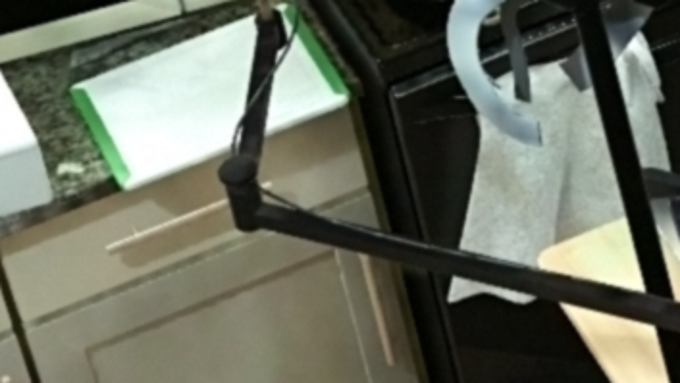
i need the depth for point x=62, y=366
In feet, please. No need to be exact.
Approximately 18 feet.
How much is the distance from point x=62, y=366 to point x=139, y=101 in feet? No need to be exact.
Approximately 1 foot.
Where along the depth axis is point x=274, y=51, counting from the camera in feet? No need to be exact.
Approximately 16 feet.
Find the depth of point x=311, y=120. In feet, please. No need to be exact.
Approximately 17 feet.
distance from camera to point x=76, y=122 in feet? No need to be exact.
Approximately 17 feet.
